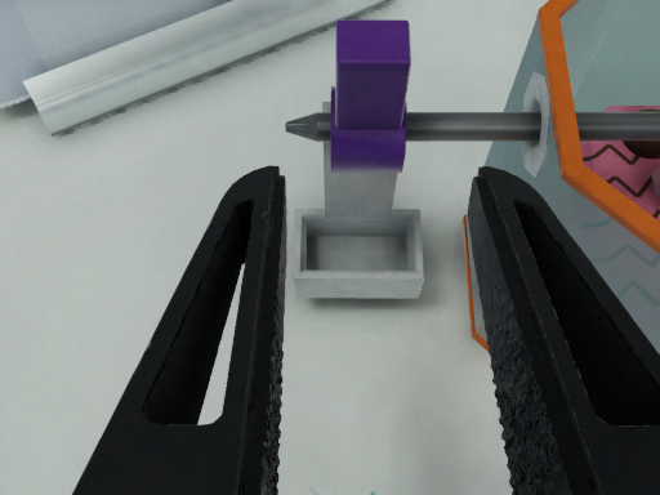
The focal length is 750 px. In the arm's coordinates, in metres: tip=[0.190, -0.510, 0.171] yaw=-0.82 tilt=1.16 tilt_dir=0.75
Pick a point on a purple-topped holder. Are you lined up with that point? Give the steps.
Purple-topped holder: at (355, 239)
Going straight down, the gripper lands at: (357, 382)
Offset right in the image ≈ 0.001 m
Offset up in the image ≈ 0.042 m
Image right, in the arm's axes = (cos(yaw), sin(yaw)) = (cos(-0.82), sin(-0.82)) = (0.682, -0.731)
Image up, in the arm's axes = (-sin(yaw), cos(yaw)) = (0.731, 0.682)
Move = offset right × image right + offset up × image up = 0.001 × (0.682, -0.731) + 0.042 × (0.731, 0.682) = (0.031, 0.028) m
Target = tip + move = (0.190, -0.510) + (0.031, 0.028) = (0.221, -0.482) m
Distance to move = √(0.031² + 0.028²) = 0.042 m
Lined up (within 0.02 m)? 0.042 ≥ 0.02, so no
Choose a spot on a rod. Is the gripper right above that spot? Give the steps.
Rod: at (427, 132)
Going straight down, the gripper lands at: (357, 382)
Offset right in the image ≈ 0.014 m
Offset up in the image ≈ 0.032 m
Image right, in the arm's axes = (cos(yaw), sin(yaw)) = (cos(-0.82), sin(-0.82)) = (0.682, -0.731)
Image up, in the arm's axes = (-sin(yaw), cos(yaw)) = (0.731, 0.682)
Move = offset right × image right + offset up × image up = 0.014 × (0.682, -0.731) + 0.032 × (0.731, 0.682) = (0.033, 0.012) m
Target = tip + move = (0.190, -0.510) + (0.033, 0.012) = (0.223, -0.498) m
Distance to move = √(0.033² + 0.012²) = 0.035 m
Lined up (within 0.02 m)? 0.035 ≥ 0.02, so no
